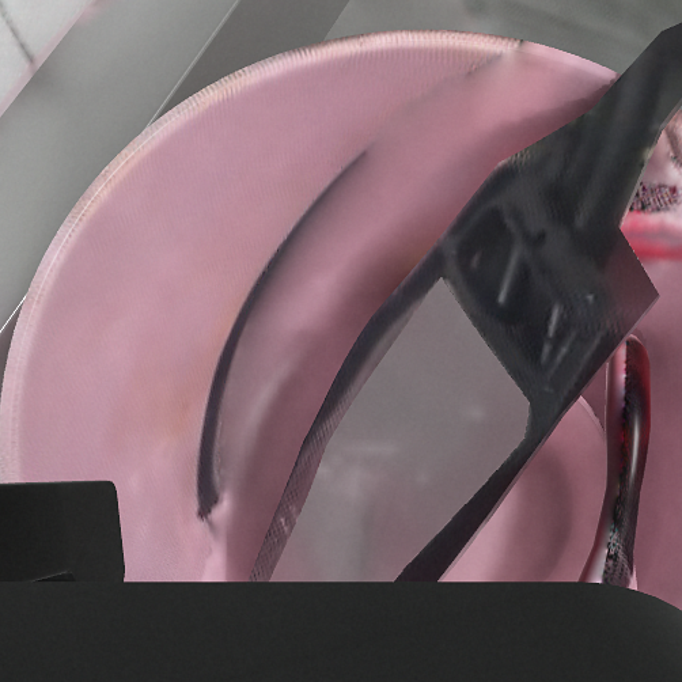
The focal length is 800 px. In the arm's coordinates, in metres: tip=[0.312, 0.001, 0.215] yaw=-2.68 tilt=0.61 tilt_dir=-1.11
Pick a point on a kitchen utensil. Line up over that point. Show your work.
Kitchen utensil: at (351, 514)
Where the gripper would land: (424, 621)
Error right in the picture ≈ -0.029 m
Error up in the picture ≈ 0.040 m
Picture right, in the arm's axes = (cos(yaw), sin(yaw)) = (cos(-2.68), sin(-2.68)) = (-0.895, -0.445)
Picture up, in the arm's axes = (-sin(yaw), cos(yaw)) = (0.445, -0.895)
Move = error right * picture right + error up * picture up = -0.029 * (-0.895, -0.445) + 0.040 * (0.445, -0.895) = (0.044, -0.023) m
New position = tip + move = (0.312, 0.001) + (0.044, -0.023) = (0.356, -0.022) m
Distance to move = sqrt(0.044^2 + (-0.023)^2) = 0.050 m
Lined up before moving (within 0.02 m)? 0.050 >= 0.02, so no
